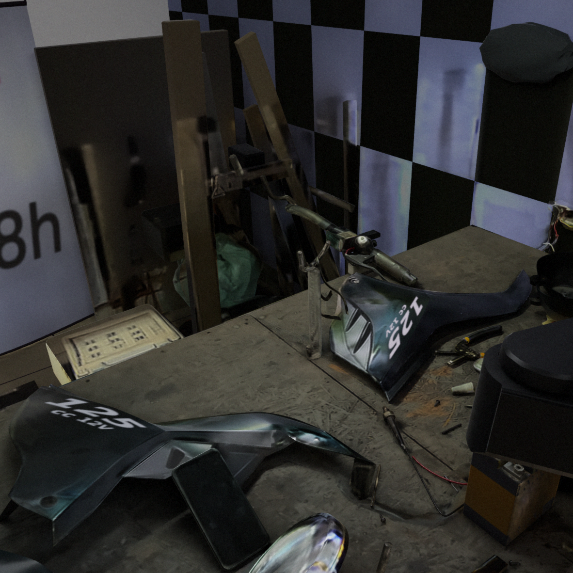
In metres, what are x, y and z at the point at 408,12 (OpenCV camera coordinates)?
(0.428, -0.959, 2.093)

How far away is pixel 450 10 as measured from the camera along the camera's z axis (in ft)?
6.405

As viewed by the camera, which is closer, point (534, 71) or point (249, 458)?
point (249, 458)

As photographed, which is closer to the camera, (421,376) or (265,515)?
(265,515)

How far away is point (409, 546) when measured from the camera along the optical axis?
2.598 ft

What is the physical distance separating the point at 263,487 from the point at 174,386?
304mm

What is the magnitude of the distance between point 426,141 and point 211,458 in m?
1.696

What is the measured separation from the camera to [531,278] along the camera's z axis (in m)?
1.335

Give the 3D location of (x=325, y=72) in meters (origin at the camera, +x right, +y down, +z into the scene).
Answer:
(0.167, -0.914, 2.544)

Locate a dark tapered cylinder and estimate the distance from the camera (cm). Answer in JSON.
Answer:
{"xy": [387, 414], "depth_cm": 99.2}

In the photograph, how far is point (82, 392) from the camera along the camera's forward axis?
1099mm

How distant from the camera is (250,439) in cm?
91.7

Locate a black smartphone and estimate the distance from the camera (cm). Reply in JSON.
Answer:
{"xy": [198, 474], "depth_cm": 82.0}

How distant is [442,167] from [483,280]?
34.41 inches

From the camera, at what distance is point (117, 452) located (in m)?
0.852

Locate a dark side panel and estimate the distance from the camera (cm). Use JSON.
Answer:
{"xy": [60, 474], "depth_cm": 82.7}

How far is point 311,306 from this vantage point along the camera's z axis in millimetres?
1123

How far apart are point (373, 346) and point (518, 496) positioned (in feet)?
1.419

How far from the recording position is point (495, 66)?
1807 millimetres

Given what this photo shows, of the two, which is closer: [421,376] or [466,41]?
[421,376]
